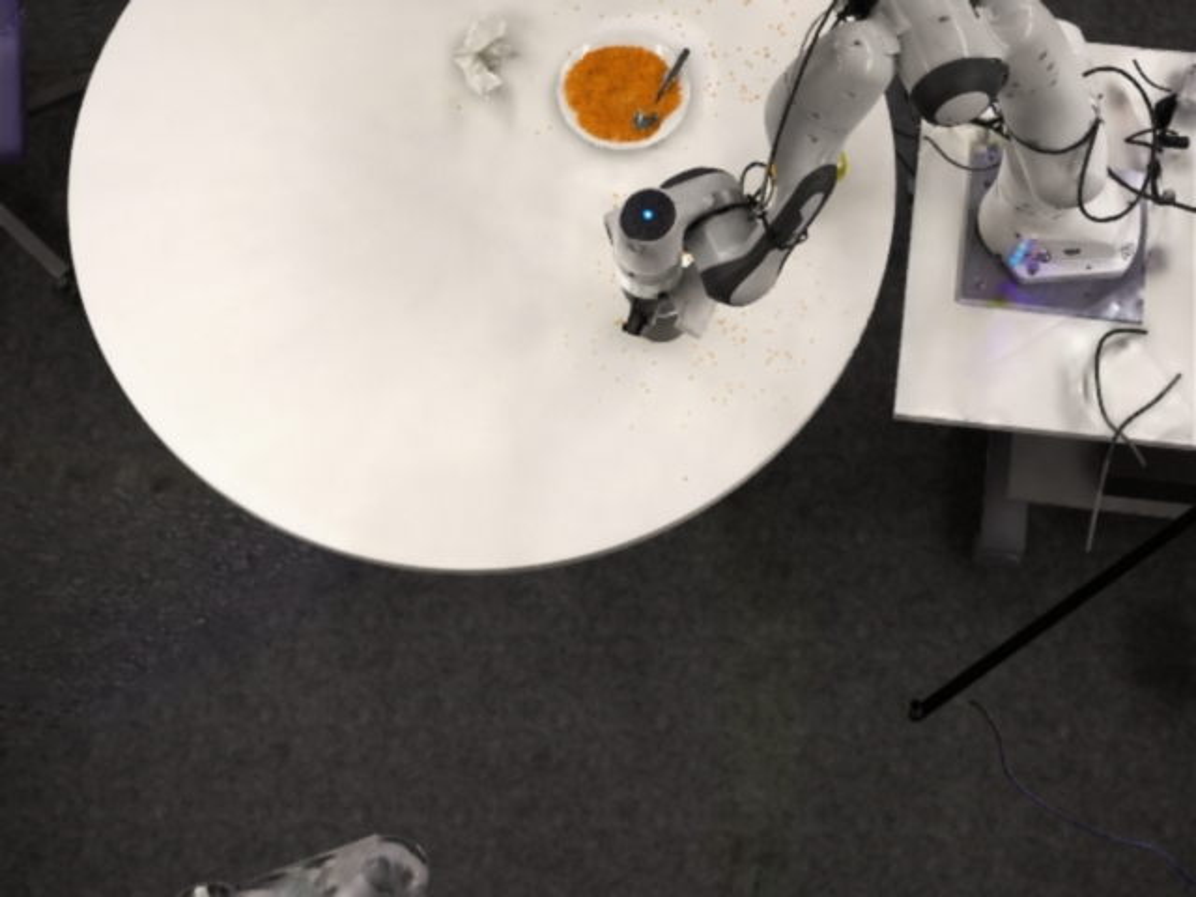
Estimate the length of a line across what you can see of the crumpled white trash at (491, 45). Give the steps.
Actual size ≈ 9.9 cm
Edges: (467, 81), (506, 24)
Size in the image = √((506 - 467)² + (81 - 24)²) = 69 px
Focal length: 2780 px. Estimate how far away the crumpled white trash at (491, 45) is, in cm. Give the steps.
Distance from the camera = focal length × actual size / size in the image = 2780 × 9.9 / 69 = 398.9 cm
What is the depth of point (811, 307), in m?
3.935
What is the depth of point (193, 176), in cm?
403.1
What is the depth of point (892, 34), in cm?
330.2
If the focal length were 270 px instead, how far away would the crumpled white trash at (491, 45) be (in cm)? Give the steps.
Distance from the camera = focal length × actual size / size in the image = 270 × 9.9 / 69 = 38.7 cm
